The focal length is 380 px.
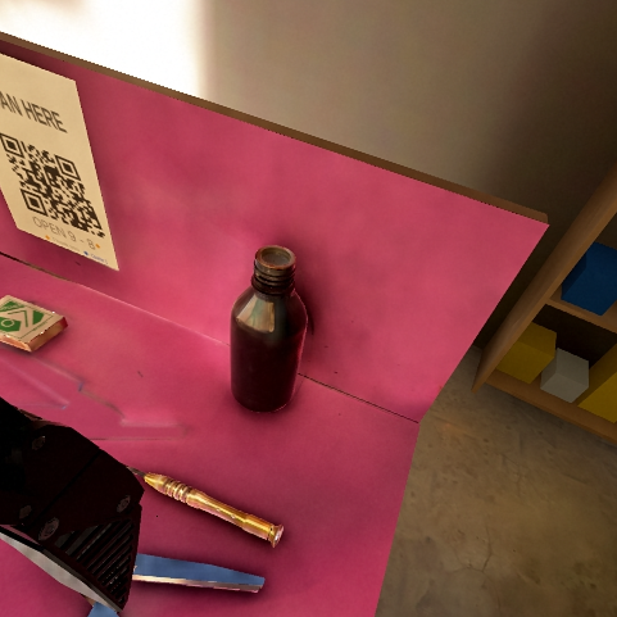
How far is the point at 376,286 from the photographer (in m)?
0.25

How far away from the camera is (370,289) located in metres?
0.25

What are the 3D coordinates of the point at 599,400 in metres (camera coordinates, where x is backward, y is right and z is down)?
(-1.212, 0.989, 0.324)

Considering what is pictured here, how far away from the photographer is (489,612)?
79.2cm

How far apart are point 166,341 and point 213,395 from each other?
0.07 meters

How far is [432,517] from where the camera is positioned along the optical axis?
958mm

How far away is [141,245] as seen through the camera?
12.32 inches

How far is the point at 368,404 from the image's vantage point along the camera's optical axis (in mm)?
311

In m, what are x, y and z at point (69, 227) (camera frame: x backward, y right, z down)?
(-0.332, -0.190, -0.059)

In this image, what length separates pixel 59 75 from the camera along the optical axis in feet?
0.85

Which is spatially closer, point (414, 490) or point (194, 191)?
point (194, 191)

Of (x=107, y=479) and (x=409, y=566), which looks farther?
(x=409, y=566)

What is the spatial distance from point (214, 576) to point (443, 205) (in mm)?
236

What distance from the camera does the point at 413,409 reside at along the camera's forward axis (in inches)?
11.74

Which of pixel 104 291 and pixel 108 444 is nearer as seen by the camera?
pixel 108 444

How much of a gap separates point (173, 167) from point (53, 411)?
0.18 metres

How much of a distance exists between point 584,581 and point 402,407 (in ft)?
3.56
